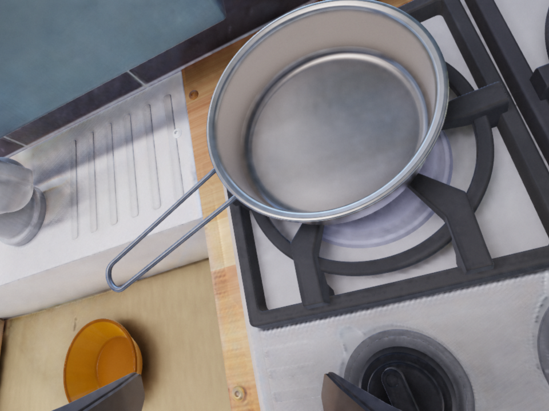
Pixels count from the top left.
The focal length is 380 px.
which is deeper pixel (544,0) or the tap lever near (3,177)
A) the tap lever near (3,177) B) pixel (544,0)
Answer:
A
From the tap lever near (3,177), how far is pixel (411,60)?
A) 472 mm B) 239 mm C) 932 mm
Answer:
B
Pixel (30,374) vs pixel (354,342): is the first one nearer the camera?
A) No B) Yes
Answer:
A
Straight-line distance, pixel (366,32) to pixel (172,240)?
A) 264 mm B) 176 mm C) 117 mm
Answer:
B
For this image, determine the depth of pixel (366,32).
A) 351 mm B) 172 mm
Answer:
B
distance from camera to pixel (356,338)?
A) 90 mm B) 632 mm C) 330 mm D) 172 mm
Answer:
D
